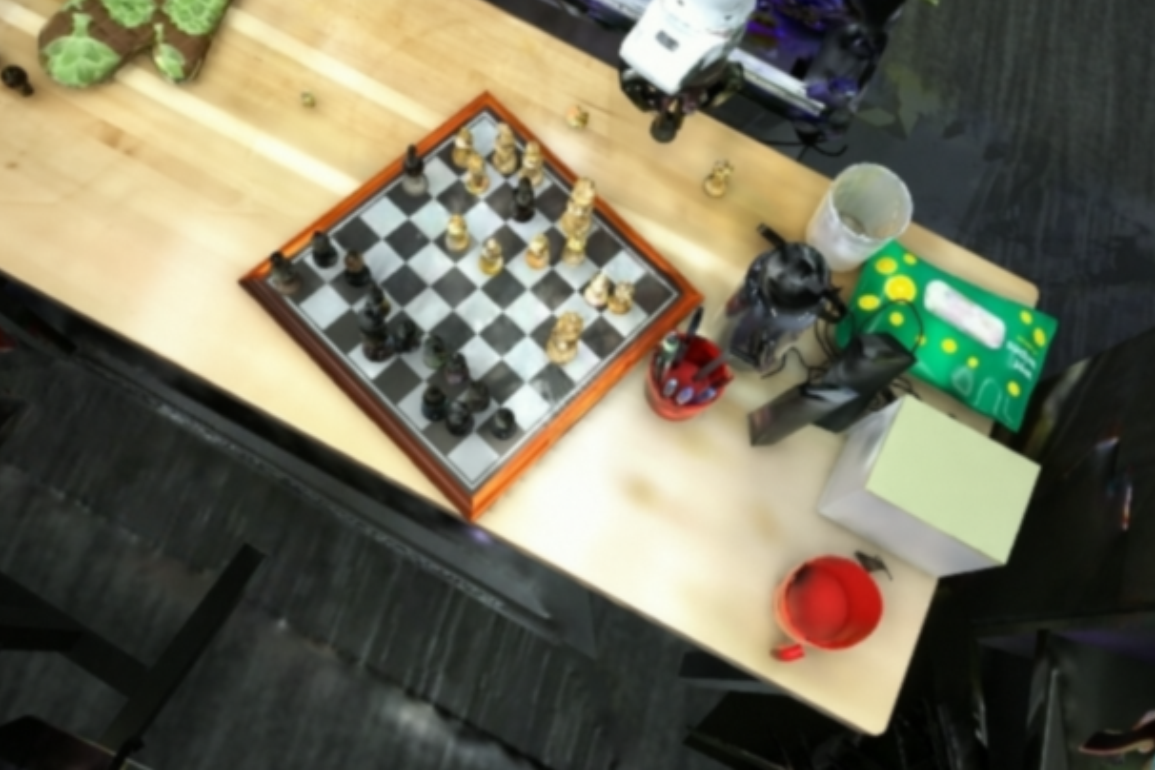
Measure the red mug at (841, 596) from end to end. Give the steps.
Physical size: about 11.0 cm
Opposite edges: (781, 627), (874, 580)
Size in the image = sqrt((874 - 781)^2 + (627 - 580)^2) = 104 px
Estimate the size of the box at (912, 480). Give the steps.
Physical size: about 20.9 cm
Opposite edges: (845, 444), (1015, 536)
Size in the image = sqrt((1015 - 845)^2 + (536 - 444)^2) = 193 px
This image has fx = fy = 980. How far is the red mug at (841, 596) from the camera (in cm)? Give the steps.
Distance from the camera = focal length * physical size / size in the image = 980 * 11.0 / 104 = 103.7 cm
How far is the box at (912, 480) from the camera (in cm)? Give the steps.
Distance from the camera = focal length * physical size / size in the image = 980 * 20.9 / 193 = 106.1 cm
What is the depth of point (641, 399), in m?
1.133
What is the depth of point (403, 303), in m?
1.107
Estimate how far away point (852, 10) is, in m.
1.521
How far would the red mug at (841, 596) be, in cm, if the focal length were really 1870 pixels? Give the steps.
Distance from the camera = focal length * physical size / size in the image = 1870 * 11.0 / 104 = 197.8 cm
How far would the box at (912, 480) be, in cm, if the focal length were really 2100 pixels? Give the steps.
Distance from the camera = focal length * physical size / size in the image = 2100 * 20.9 / 193 = 227.4 cm
